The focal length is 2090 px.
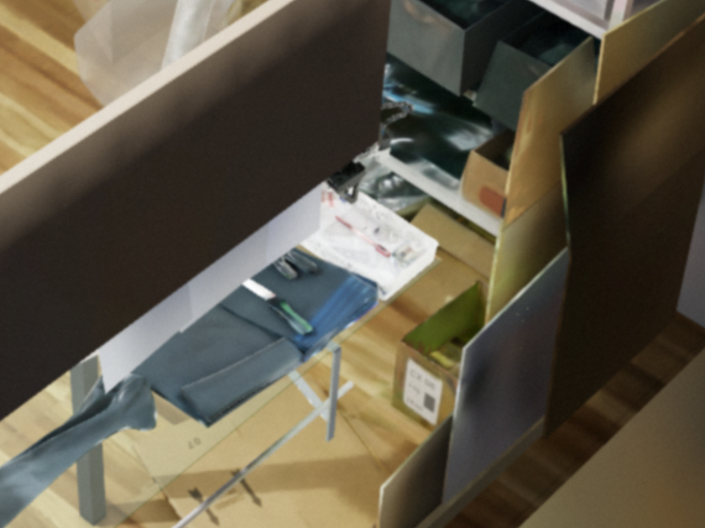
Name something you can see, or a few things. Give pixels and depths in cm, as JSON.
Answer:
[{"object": "white tray", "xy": [318, 244], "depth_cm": 397.3}]

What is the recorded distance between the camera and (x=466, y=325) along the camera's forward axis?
5.080 meters

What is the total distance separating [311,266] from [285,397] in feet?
3.338

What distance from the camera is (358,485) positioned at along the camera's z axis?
15.502 feet

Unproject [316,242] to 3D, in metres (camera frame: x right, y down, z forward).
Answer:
(-0.069, -0.040, 3.976)

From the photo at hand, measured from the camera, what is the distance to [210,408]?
3.672 metres

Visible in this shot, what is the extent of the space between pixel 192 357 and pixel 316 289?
0.280m

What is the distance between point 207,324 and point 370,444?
109.3 centimetres

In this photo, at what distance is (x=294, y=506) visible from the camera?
4.670m

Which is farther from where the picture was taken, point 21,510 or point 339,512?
point 339,512

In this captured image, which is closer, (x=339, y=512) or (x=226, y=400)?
(x=226, y=400)

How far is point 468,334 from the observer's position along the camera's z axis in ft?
16.638

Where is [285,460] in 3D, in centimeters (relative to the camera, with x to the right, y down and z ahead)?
(-15.3, 44.8, 476.0)

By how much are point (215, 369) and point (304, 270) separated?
0.918 ft

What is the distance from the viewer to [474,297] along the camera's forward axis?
5029 millimetres

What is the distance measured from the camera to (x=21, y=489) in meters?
3.544

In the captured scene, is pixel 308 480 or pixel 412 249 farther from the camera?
pixel 308 480

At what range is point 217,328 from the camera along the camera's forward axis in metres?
3.839
